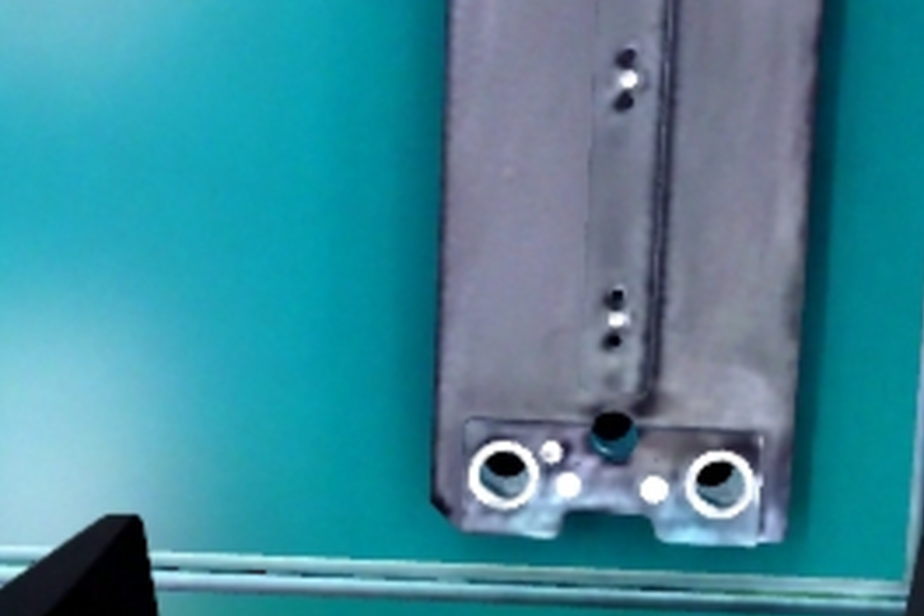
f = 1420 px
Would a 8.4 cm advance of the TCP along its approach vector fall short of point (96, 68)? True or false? True
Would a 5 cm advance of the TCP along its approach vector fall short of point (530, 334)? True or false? True
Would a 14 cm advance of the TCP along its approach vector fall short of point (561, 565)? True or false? False
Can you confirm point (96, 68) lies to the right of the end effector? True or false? False
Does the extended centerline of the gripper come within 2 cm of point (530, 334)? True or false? False
